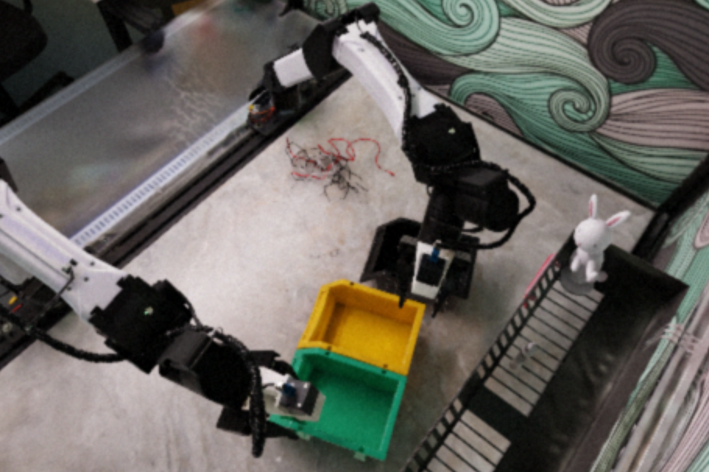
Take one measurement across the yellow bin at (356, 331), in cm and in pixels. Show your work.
Actual size ≈ 18.1 cm
Edge pixels: (312, 311), (415, 339)
Apparent size = √((415 - 312)² + (339 - 311)²) = 107 px
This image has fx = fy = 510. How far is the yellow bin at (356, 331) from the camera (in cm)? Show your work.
Distance from the camera = focal length · actual size / apparent size = 510 · 18.1 / 107 = 86.3 cm
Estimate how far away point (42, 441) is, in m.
0.79
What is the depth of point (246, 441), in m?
0.78
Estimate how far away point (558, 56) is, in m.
0.97
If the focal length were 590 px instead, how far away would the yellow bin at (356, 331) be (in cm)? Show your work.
Distance from the camera = focal length · actual size / apparent size = 590 · 18.1 / 107 = 99.8 cm
